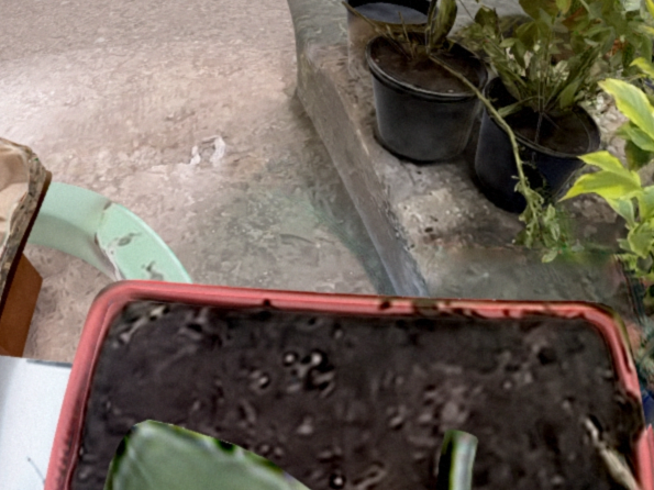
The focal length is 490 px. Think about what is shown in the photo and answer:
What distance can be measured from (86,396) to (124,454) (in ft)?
0.358

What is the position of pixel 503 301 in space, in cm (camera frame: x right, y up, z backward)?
(6.6, -2.1, -17.5)

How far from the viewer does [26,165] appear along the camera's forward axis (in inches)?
10.78

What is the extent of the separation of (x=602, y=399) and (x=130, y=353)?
0.174 m

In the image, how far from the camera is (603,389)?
157mm

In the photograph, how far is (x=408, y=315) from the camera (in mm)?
178

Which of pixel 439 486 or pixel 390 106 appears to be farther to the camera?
pixel 390 106

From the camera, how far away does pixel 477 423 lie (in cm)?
15.5

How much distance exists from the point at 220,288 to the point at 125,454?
0.375 ft

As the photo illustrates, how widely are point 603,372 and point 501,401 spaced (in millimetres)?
43

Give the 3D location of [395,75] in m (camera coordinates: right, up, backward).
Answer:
(0.083, 0.208, -0.573)

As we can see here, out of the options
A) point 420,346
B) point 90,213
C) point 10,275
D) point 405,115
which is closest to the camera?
point 420,346

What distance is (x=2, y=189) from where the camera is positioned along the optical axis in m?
0.261

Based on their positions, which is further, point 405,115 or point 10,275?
point 405,115

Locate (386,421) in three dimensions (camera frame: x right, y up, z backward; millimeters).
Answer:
(19, -58, -153)

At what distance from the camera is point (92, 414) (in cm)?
15.4

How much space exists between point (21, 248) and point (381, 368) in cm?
24.6

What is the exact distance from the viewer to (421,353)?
16.9 centimetres

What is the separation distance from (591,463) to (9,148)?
0.352 metres

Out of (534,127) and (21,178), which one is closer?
(21,178)

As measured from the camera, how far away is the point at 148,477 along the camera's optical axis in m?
0.067

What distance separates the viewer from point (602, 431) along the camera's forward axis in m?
0.149

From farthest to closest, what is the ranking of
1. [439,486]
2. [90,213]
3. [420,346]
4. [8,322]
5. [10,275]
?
[90,213] > [8,322] > [10,275] > [420,346] > [439,486]
